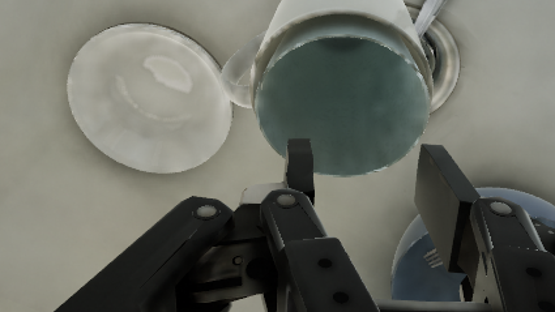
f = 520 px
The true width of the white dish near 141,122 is 14 cm.
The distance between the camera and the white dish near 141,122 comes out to 47 cm.
